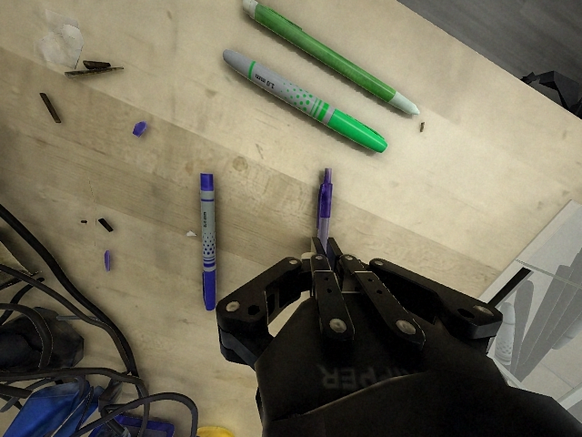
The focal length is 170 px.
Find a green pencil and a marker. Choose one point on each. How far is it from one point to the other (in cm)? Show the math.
Green pencil: at (401, 102), depth ≈ 12.7 cm
Marker: at (257, 72), depth ≈ 11.7 cm
Offset across the image ≈ 10.6 cm
Depth offset = 12.7 - 11.7 = 1.0 cm
Straight-line distance = √(offset across the image² + depth offset²) = √(10.6² + 1.0²) = 10.6 cm
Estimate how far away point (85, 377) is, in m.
0.212
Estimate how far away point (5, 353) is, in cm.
16.2
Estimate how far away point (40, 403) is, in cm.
19.6
